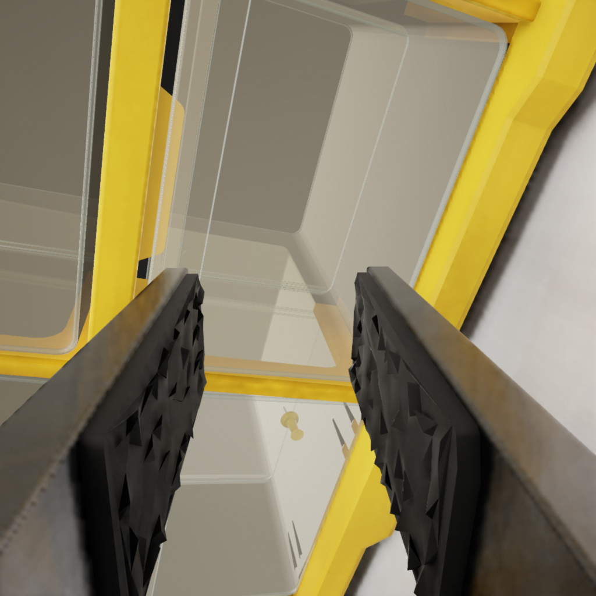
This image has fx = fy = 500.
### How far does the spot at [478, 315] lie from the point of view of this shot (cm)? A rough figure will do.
16 cm

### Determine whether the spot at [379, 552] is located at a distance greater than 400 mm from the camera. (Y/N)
N

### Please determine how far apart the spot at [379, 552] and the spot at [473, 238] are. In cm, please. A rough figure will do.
14 cm

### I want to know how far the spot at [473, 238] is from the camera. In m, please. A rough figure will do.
0.14 m

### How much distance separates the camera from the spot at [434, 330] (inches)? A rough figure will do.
2 in

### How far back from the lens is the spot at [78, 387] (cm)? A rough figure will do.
5 cm

